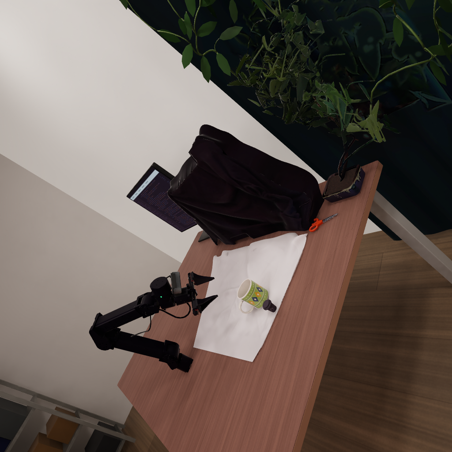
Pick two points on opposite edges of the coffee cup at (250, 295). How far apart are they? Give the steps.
True span ≈ 11.4 cm
Edges: (241, 311), (258, 284)
Span in pixels = √((258 - 241)² + (311 - 284)²) = 32 px
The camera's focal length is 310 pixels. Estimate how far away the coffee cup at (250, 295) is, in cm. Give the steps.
Depth = focal length · true span / span in pixels = 310 · 11.4 / 32 = 110.4 cm
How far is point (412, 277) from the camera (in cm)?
154.9
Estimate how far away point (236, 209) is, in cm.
135.9
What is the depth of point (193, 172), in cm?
125.7
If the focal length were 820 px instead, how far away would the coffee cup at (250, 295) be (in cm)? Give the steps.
Depth = focal length · true span / span in pixels = 820 · 11.4 / 32 = 292.1 cm
